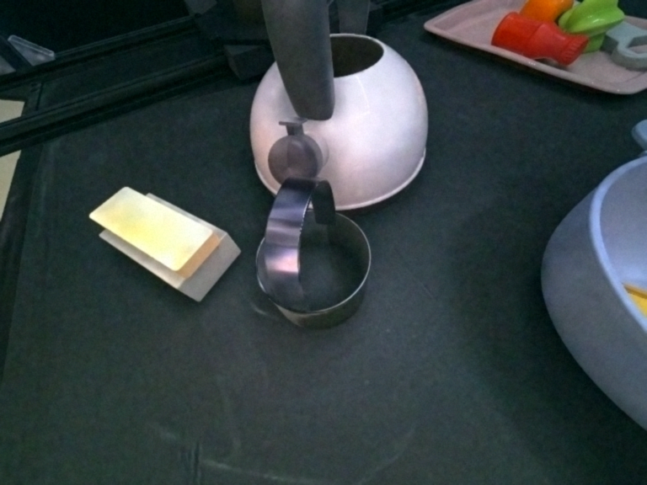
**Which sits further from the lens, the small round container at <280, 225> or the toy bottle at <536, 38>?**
the toy bottle

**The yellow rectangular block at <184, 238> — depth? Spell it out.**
one hundred twenty millimetres

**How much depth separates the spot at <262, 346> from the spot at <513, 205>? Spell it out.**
thirty-one millimetres

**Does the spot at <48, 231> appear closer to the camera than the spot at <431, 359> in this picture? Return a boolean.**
false

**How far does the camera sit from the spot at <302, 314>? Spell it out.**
ninety-seven millimetres

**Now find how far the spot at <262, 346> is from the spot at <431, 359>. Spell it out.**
eighty-two millimetres

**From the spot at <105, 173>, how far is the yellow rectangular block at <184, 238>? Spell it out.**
one hundred fifty-eight millimetres

